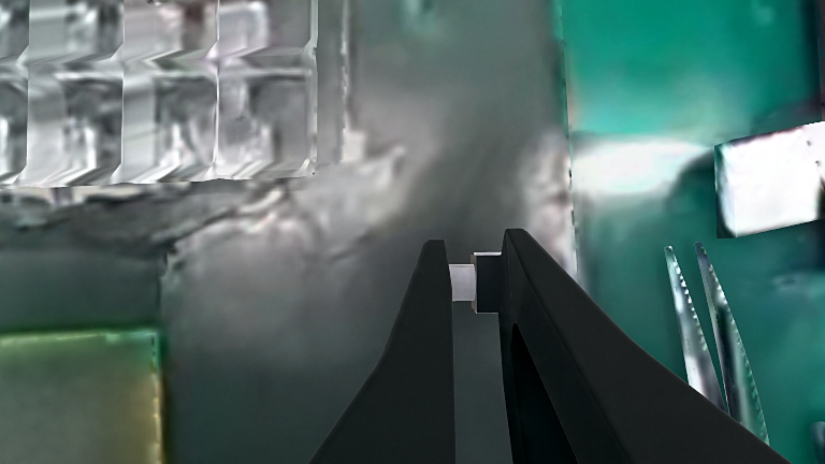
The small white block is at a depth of 111 millimetres.
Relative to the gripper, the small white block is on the right.
